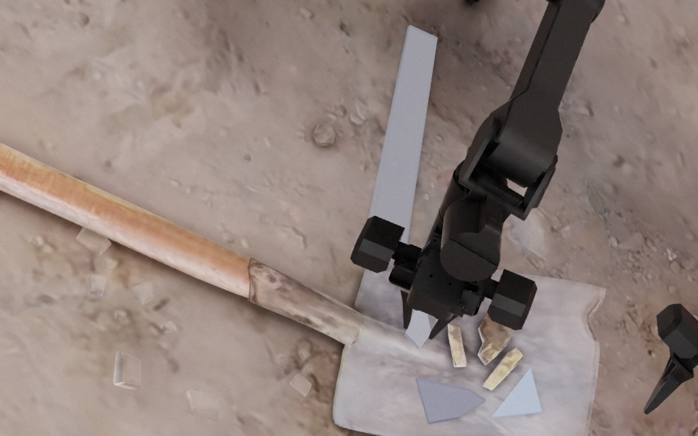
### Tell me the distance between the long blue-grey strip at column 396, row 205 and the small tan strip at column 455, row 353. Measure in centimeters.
~20cm.

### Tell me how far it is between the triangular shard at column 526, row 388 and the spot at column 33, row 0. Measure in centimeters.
~66cm.

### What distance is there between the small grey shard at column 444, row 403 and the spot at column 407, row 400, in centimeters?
~4cm.

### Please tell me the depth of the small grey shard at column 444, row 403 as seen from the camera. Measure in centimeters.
~212cm.

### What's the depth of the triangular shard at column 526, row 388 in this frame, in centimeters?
~215cm.

